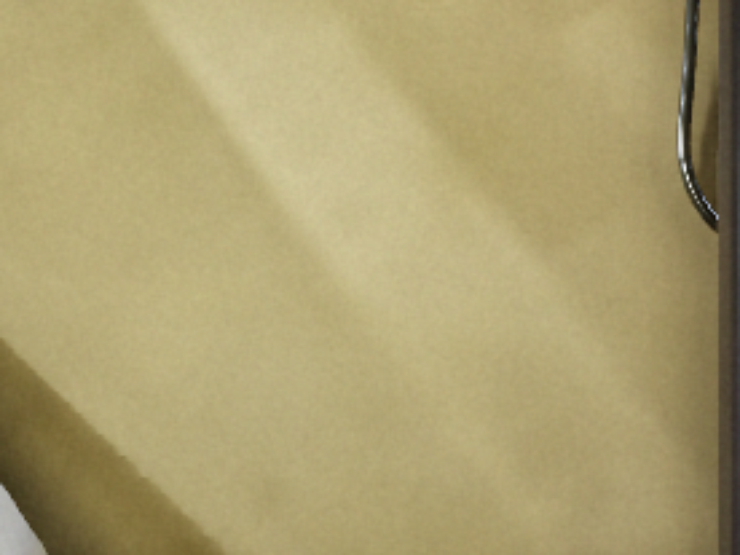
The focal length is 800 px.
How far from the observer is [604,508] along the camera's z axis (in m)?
0.101

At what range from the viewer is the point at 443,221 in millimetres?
114

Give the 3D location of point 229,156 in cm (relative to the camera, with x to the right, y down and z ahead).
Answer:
(-1.9, -1.8, 12.1)

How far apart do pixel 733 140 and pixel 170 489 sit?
83mm

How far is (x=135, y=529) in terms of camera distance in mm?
110

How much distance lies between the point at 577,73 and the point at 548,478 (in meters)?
0.060

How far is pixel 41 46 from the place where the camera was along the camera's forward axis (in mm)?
130

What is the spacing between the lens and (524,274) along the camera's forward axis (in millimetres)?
111

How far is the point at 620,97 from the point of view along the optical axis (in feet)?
0.379

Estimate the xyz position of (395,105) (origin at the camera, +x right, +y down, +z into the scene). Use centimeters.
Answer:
(0.5, -2.6, 12.0)

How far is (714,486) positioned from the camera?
0.099 meters

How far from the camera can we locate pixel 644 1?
11.9 cm

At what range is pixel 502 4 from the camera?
12.2 cm

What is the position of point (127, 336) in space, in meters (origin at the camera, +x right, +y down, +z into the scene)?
(-0.030, 0.007, 0.116)
